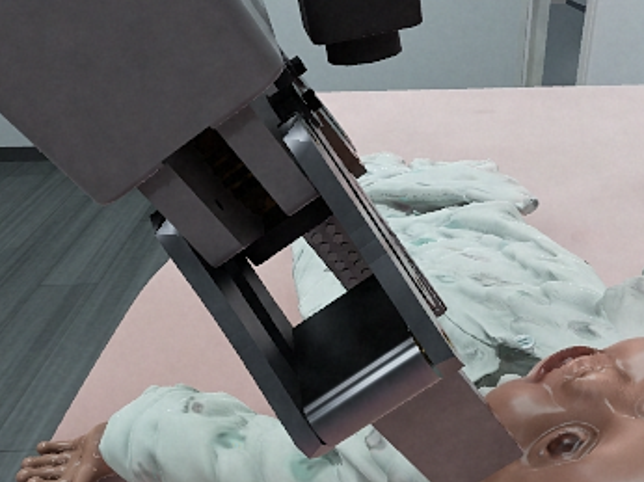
Question: Give me the range from the camera to the point at [605, 425]. Use centimeters.
Answer: About 20.8 cm.

Question: How much farther from the viewer is the point at [161, 466] than the point at [296, 188] in centimeters?
Answer: My estimate is 18.9 cm.

Question: Give me the range from the camera to the point at [630, 285]. Use centimeters.
Answer: About 32.4 cm.

Question: Of the point at [25, 127] and the point at [354, 445], which is a longer way from the camera?
Answer: The point at [354, 445].

Question: What's the spatial distance between the point at [25, 127] and the point at [296, 188] in centimeters?
Answer: I get 4.3 cm.

Question: Find the real distance, not the image one, between the point at [354, 445] and the point at [226, 218]. Use centimeters.
Answer: Close to 19.9 cm.

Question: Estimate the camera's range to the point at [226, 218]. Use centimeters.
Answer: 12.4 cm from the camera.

